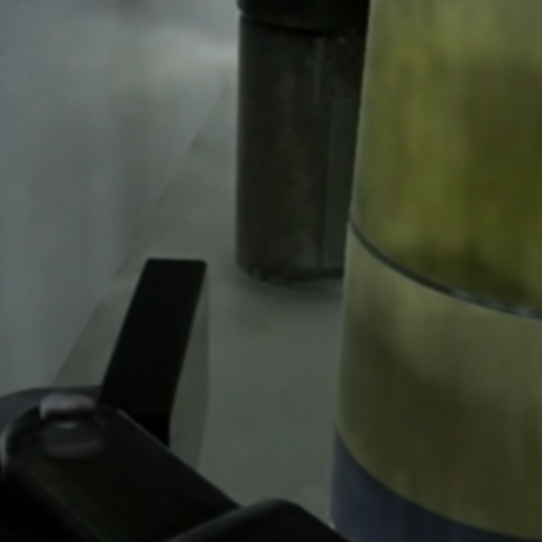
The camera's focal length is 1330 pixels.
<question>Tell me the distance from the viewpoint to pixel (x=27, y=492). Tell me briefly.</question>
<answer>Measured from the camera, pixel (x=27, y=492) is 4.3 inches away.</answer>
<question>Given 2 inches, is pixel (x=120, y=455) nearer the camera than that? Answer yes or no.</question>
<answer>No.</answer>
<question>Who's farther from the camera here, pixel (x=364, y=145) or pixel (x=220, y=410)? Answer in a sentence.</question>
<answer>Seen from the camera, of pixel (x=364, y=145) and pixel (x=220, y=410) the further one is pixel (x=220, y=410).</answer>
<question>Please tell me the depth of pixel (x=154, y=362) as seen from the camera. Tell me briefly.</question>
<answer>Judging by eye, pixel (x=154, y=362) is 5.1 inches from the camera.</answer>
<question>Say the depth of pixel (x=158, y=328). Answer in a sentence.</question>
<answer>From where the picture was taken, pixel (x=158, y=328) is about 5.4 inches away.</answer>
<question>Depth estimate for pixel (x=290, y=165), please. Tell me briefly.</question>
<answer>In camera coordinates, pixel (x=290, y=165) has a depth of 14.8 inches.</answer>
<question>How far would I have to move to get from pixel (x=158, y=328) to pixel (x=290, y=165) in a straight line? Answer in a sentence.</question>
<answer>In the real scene, pixel (x=158, y=328) and pixel (x=290, y=165) are separated by 9.6 inches, point to point.</answer>
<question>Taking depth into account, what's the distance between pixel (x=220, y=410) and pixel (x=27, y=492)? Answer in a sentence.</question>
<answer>Pixel (x=27, y=492) lies at a distance from pixel (x=220, y=410) of about 8.8 inches.</answer>
